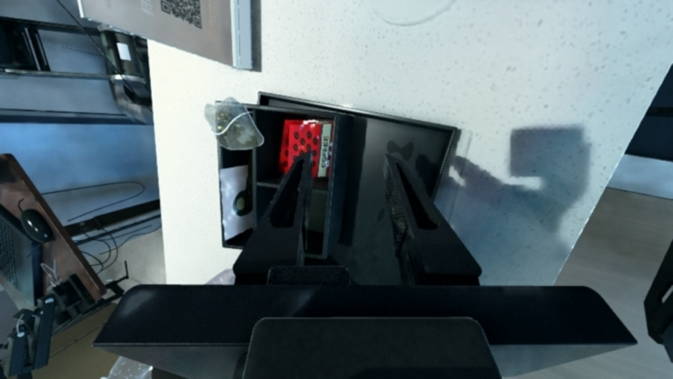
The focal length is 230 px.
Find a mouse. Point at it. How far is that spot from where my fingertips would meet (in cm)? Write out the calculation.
Where the fingertips would meet: at (346, 160), depth ≈ 12.0 cm
Mouse: at (41, 229), depth ≈ 66.9 cm
Ahead = object depth − fingertip depth = 66.9 − 12.0 = 54.9 cm
Right of the fingertips ≈ -86.0 cm
Down from the fingertips ≈ 13.0 cm
Straight-line distance = √(ahead² + right² + down²) = √(54.9² + (-86.0)² + 13.0²) = 102.9 cm
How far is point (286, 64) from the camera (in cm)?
28.9
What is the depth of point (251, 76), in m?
0.307
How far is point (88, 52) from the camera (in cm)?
112.5
